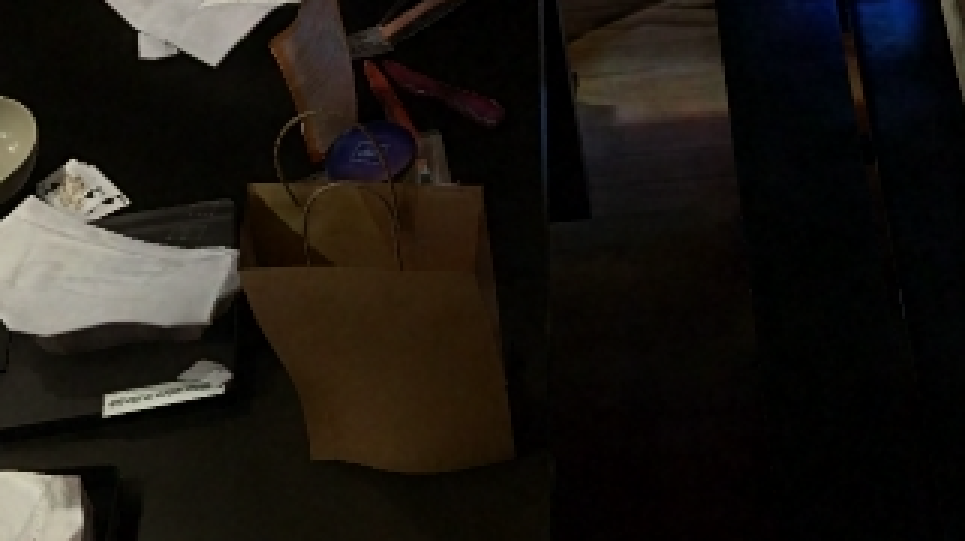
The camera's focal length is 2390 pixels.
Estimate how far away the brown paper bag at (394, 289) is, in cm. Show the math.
True size ≈ 21.9 cm
Opposite edges: (250, 307), (492, 278)
Size in pixels = √((492 - 250)² + (307 - 278)²) = 244 px
Depth = focal length · true size / size in pixels = 2390 · 21.9 / 244 = 214.5 cm
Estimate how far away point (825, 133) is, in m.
2.957
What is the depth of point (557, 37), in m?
3.326
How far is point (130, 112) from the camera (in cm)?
274.0
